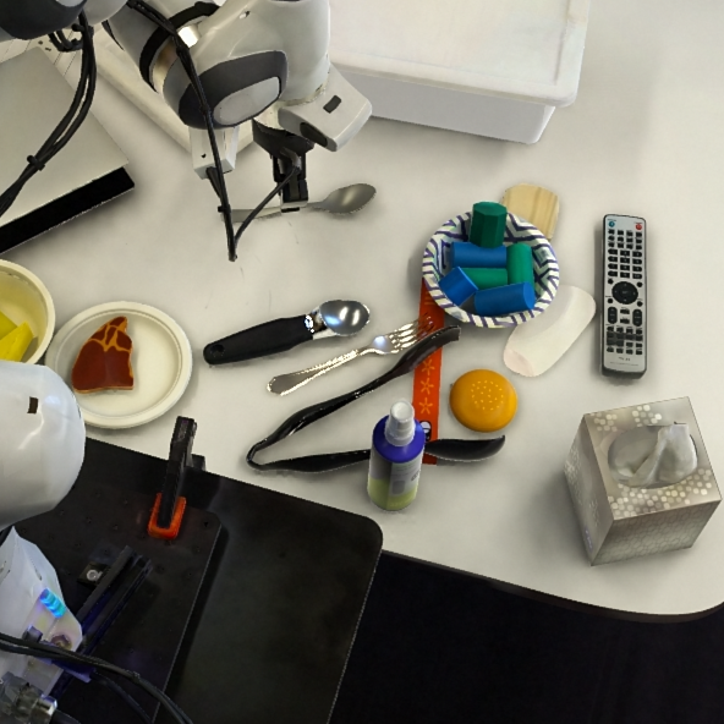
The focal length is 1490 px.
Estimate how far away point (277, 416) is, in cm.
157.1
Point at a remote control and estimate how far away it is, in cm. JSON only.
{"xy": [630, 349], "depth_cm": 161.9}
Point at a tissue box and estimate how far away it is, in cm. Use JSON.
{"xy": [662, 455], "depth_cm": 140.1}
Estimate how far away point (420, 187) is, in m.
1.724
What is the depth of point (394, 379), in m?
1.603
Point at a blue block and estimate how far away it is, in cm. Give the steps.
Position in the image: (500, 300)
Edge pixels: (474, 305), (534, 294)
Size in pixels = sqrt((534 - 474)^2 + (305 - 294)^2) = 61 px
Actual size: about 6.6 cm
Depth = focal length * actual size / size in pixels = 1490 * 6.6 / 61 = 161.2 cm
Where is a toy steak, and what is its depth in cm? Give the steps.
Position in the image: (108, 356)
Edge pixels: (77, 357), (131, 352)
Size in pixels = sqrt((131 - 77)^2 + (357 - 352)^2) = 54 px
Actual size: about 5.6 cm
Depth = focal length * actual size / size in pixels = 1490 * 5.6 / 54 = 154.5 cm
